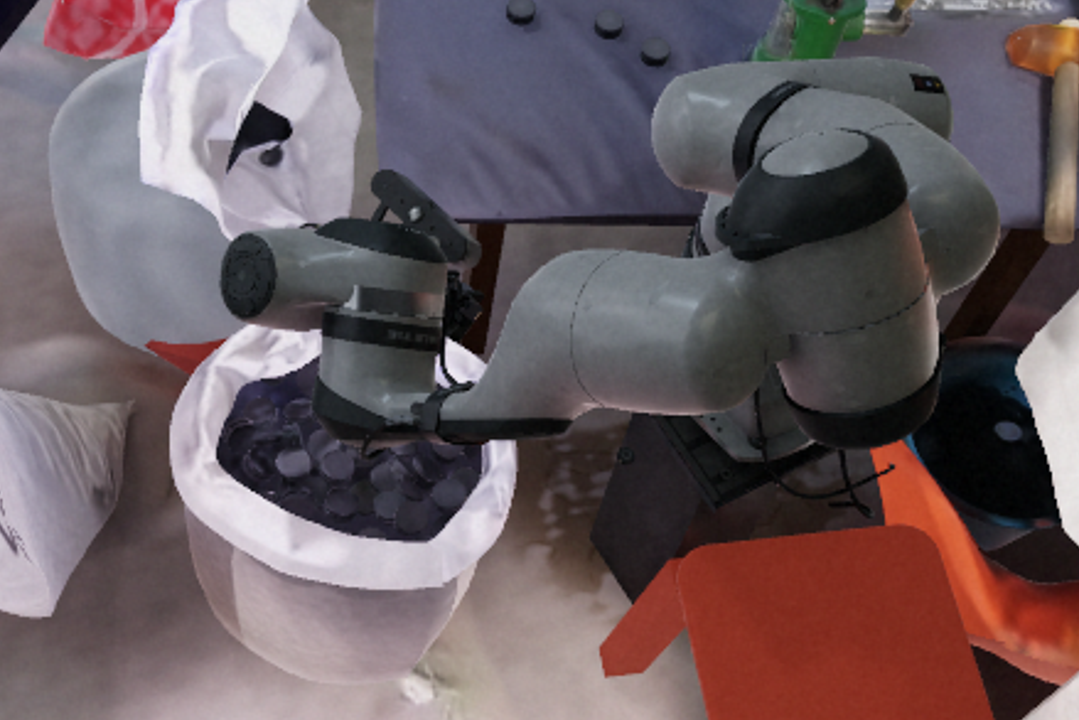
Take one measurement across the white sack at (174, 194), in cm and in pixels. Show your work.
Actual size ≈ 46.1 cm
Endpoints: (76, 283), (339, 46)
Size in the image = √((339 - 76)² + (283 - 46)²) = 354 px
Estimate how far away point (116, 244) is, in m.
1.870
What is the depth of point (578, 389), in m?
1.056
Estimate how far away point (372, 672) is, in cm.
180.8
